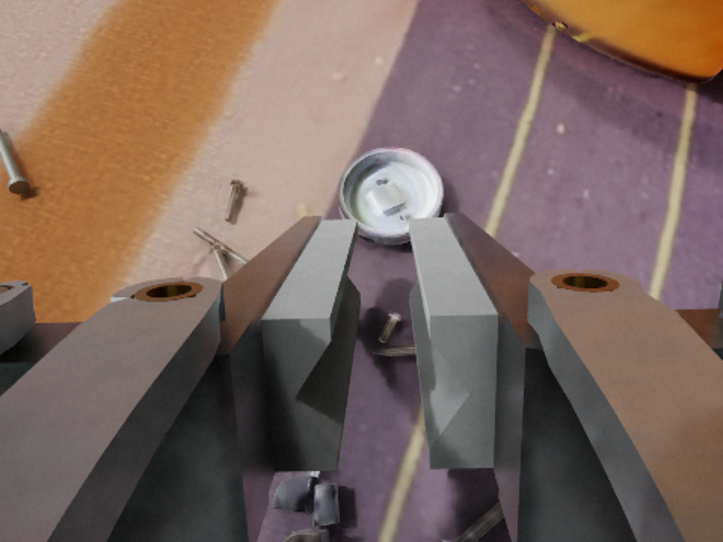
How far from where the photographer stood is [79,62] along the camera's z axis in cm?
17.7

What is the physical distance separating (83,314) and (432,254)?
0.326 ft

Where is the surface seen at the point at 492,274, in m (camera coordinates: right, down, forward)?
(0.017, 0.000, 0.073)

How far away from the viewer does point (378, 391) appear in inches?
5.23

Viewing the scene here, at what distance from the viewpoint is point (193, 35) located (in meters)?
0.179

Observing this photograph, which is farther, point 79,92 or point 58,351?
point 79,92

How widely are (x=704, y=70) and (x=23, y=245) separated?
0.191m

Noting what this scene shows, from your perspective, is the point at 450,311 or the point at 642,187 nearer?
the point at 450,311

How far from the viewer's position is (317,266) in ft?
0.275

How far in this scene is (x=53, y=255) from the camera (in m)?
0.152

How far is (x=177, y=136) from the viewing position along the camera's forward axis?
16.4cm

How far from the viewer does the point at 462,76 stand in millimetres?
167

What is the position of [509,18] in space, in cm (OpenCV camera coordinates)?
(4.6, -7.9, 17.4)

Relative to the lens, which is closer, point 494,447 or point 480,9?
point 494,447

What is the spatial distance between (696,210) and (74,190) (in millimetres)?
168

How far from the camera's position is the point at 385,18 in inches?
6.98

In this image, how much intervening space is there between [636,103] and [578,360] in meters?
0.151
